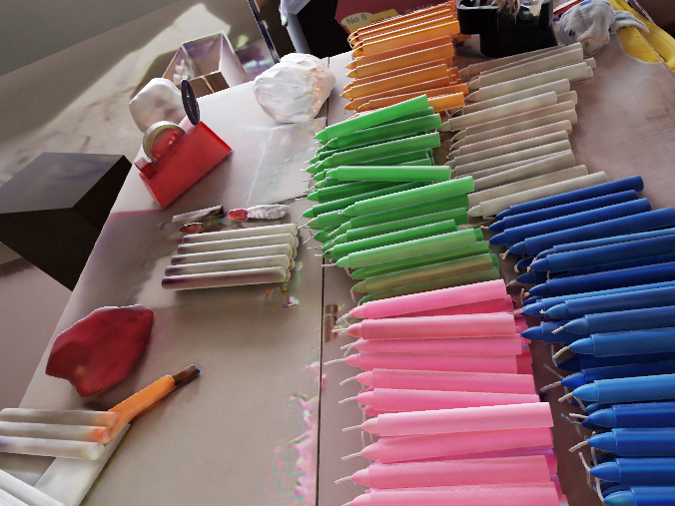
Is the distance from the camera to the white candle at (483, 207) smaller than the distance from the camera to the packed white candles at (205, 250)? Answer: Yes.
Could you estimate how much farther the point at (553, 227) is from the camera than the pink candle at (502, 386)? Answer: ~5.0 in.
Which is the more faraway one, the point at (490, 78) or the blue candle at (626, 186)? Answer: The point at (490, 78).
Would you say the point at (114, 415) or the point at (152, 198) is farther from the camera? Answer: The point at (152, 198).
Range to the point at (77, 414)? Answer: ~28.0 in.
